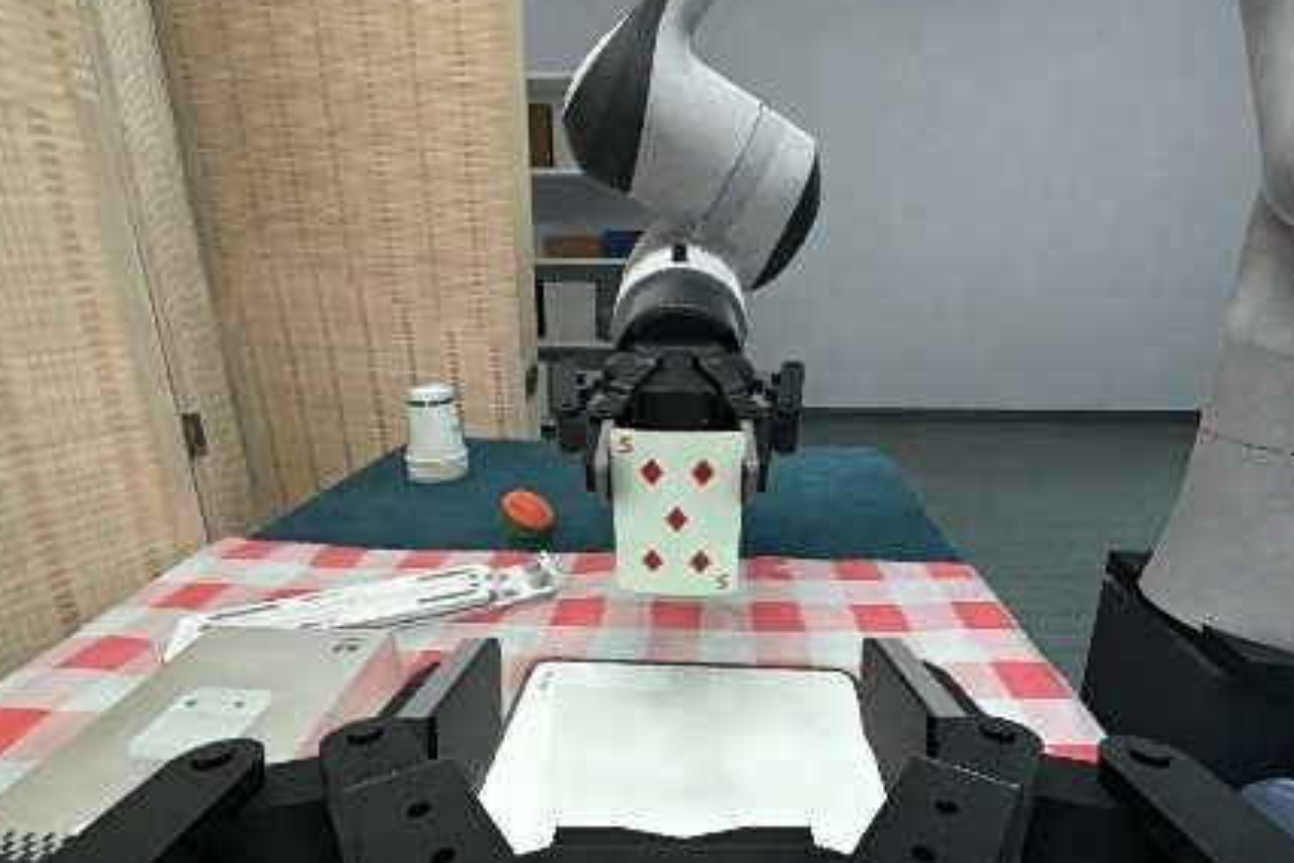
From the playing card at (x=669, y=493) to the paper cup at (x=438, y=414) it is sixty-one centimetres.
The playing card has a width of six centimetres.
The range from the camera to the playing card is twenty-nine centimetres.
